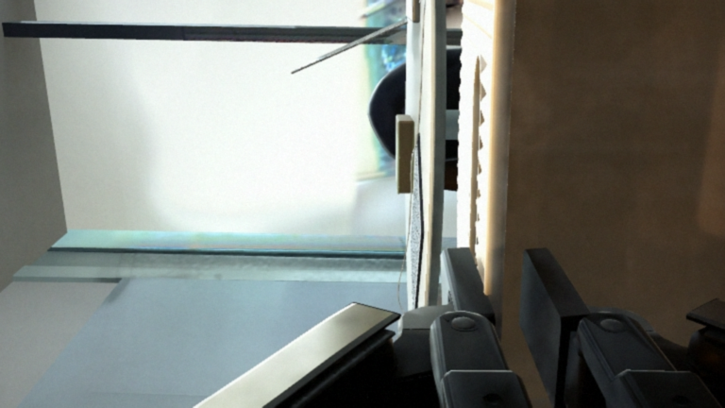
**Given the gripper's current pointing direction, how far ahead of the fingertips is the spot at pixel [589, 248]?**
5.0 inches

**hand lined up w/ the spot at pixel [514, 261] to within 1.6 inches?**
no

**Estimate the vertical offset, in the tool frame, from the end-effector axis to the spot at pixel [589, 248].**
down: 1.7 inches

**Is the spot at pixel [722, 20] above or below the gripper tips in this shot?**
above

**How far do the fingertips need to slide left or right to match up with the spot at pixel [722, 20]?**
right: 4.2 inches

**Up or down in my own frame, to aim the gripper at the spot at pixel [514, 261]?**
down

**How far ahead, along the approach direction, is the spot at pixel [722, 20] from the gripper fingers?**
5.0 inches

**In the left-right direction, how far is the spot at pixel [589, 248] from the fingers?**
right: 2.6 inches

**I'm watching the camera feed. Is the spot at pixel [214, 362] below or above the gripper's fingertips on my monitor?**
below

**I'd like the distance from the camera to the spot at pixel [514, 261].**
12.0 inches

